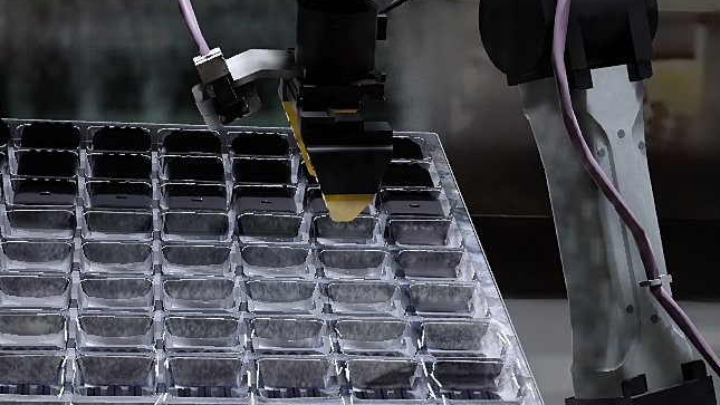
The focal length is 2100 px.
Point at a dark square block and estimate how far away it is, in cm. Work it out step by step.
Pixel: (248, 198)
Opposite edges: (233, 198), (294, 200)
Size in the image = sqrt((294 - 233)^2 + (200 - 198)^2) = 61 px
Real size ≈ 4.9 cm
Distance from the camera = focal length * real size / size in the image = 2100 * 4.9 / 61 = 168.7 cm
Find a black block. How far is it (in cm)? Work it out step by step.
Pixel: (211, 144)
Opposite edges: (163, 140), (220, 142)
Size in the image = sqrt((220 - 163)^2 + (142 - 140)^2) = 57 px
Real size ≈ 4.9 cm
Distance from the camera = focal length * real size / size in the image = 2100 * 4.9 / 57 = 180.5 cm
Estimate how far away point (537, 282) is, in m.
1.796
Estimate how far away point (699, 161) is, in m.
1.960
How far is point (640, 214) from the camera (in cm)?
125.6
